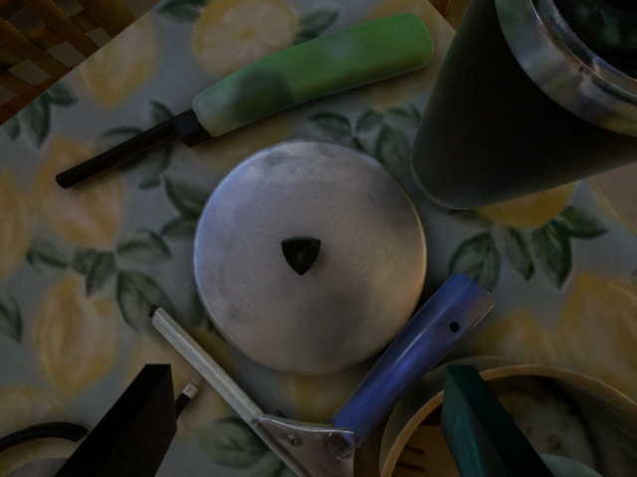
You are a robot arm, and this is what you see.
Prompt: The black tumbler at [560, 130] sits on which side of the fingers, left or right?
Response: right

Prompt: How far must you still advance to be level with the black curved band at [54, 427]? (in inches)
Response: 4.3 in

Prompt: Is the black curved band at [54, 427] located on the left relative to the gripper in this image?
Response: yes

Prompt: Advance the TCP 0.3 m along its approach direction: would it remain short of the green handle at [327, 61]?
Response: no

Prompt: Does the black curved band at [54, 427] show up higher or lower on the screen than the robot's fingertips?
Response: lower

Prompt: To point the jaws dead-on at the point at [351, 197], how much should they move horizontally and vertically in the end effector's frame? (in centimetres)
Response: right by 2.4 cm; up by 3.8 cm

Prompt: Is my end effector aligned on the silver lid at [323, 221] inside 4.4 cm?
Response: yes

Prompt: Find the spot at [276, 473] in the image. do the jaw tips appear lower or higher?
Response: higher

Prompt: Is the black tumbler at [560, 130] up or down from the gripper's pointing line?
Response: up

